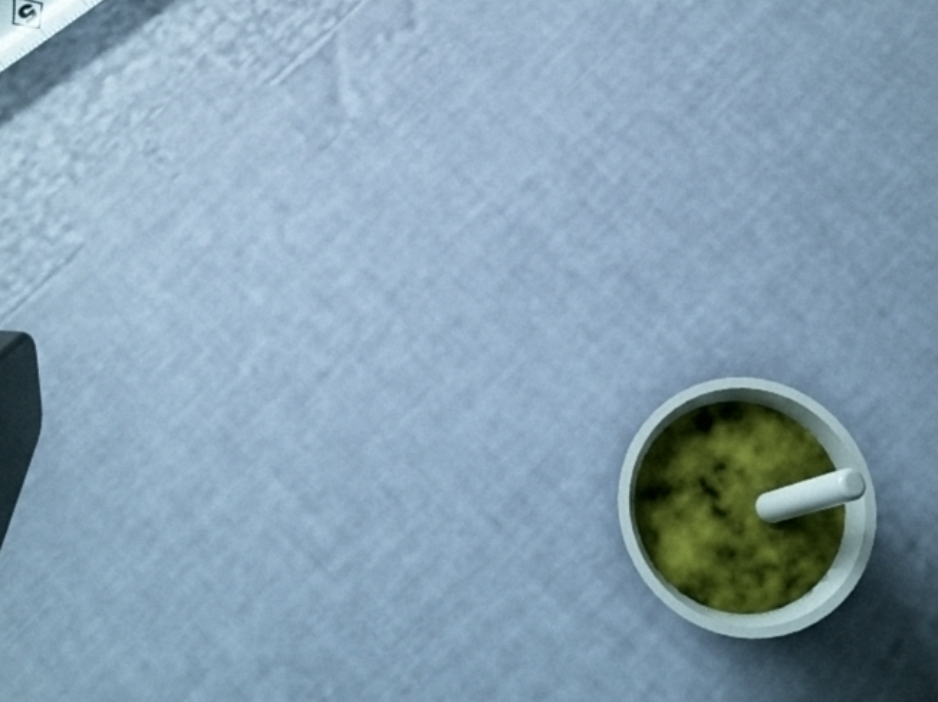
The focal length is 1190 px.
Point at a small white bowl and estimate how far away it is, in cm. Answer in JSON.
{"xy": [741, 491], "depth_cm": 19.5}
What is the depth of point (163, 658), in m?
0.209
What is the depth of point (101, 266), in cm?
22.4
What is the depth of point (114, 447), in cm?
21.7
